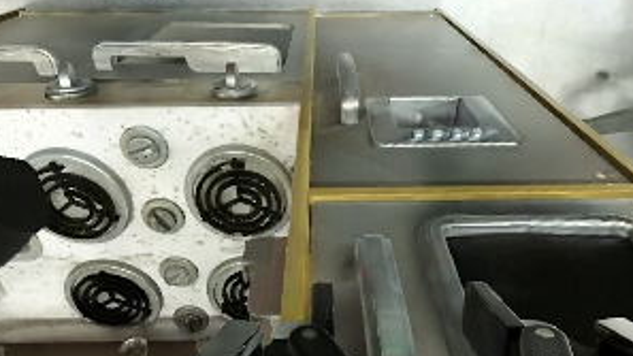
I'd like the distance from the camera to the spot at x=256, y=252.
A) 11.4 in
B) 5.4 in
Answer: A)
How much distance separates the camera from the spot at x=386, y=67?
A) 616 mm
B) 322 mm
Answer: A)
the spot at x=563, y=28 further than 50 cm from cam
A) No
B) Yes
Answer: B)
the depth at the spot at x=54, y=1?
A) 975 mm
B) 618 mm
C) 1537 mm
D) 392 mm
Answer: A)
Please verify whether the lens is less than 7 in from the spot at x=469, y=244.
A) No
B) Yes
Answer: A)
